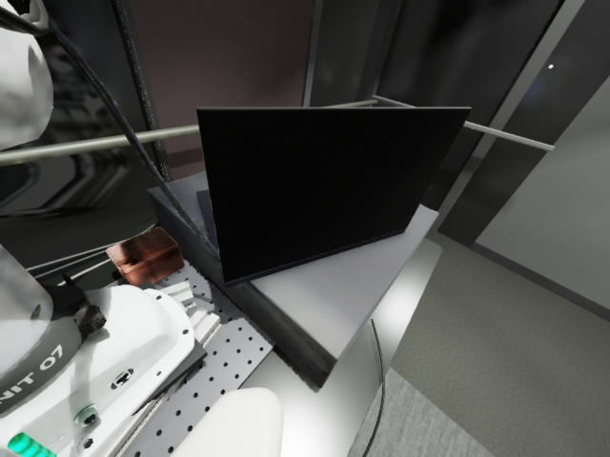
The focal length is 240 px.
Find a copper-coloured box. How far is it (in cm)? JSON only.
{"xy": [152, 248], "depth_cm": 42.4}
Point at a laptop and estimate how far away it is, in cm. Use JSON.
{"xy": [321, 202], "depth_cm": 30.9}
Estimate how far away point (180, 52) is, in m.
0.94
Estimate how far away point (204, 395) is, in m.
0.33
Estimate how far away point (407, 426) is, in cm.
108.1
